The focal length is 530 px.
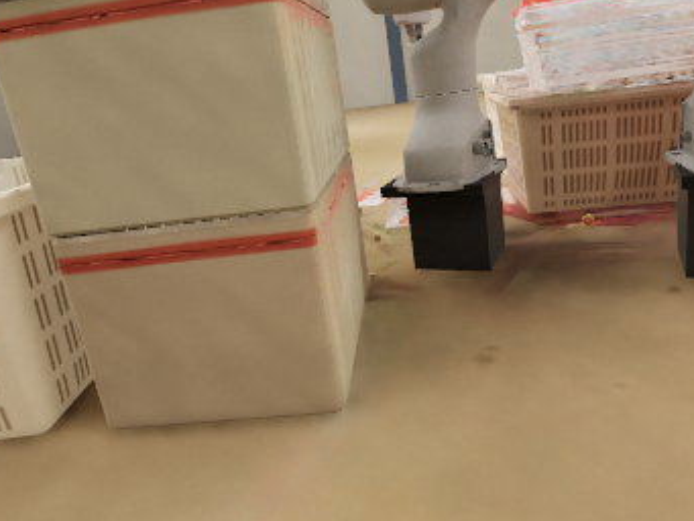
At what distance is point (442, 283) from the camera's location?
912mm

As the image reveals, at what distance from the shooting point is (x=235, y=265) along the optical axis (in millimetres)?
566

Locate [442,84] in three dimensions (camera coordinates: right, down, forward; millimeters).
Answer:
(158, -291, 855)

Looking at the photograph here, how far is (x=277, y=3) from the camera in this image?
0.477m

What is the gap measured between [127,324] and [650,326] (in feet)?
2.095

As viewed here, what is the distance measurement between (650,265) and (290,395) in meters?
0.620

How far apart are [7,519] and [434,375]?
0.463 metres

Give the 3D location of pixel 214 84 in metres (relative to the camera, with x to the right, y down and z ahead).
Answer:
(-0.126, -0.169, 0.503)

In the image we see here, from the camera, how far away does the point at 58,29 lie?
0.501 meters

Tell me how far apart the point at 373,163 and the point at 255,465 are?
1677 mm

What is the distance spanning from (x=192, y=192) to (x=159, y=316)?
14.8cm

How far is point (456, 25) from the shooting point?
819 millimetres

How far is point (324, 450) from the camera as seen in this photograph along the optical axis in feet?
1.860

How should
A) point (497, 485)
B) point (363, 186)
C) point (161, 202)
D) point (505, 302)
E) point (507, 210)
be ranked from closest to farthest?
point (497, 485) → point (161, 202) → point (505, 302) → point (507, 210) → point (363, 186)

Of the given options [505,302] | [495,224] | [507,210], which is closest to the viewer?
[505,302]

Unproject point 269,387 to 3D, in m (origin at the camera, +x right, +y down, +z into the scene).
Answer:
(-0.086, 0.141, 0.614)

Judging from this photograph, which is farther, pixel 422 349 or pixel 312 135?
pixel 422 349

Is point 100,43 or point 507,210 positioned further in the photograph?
point 507,210

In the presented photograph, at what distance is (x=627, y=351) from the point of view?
0.643 meters

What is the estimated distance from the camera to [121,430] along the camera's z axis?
660mm

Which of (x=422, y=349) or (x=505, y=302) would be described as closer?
(x=422, y=349)

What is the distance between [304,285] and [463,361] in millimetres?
244

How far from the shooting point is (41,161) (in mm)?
551
